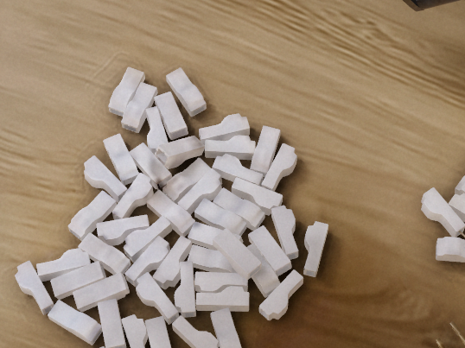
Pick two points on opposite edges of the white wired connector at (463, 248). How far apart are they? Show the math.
Real span ≈ 1.2 cm
Opposite edges: (462, 262), (464, 240)
Apparent span = √((464 - 462)² + (262 - 240)²) = 22 px
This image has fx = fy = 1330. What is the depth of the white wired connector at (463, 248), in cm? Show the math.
Distance = focal length × real span / apparent span = 1330 × 1.2 / 22 = 72.5 cm
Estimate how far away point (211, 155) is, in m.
0.714
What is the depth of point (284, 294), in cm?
67.4
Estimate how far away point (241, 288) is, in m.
0.675
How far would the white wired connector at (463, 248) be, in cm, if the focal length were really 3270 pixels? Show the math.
Distance = focal length × real span / apparent span = 3270 × 1.2 / 22 = 178.4 cm
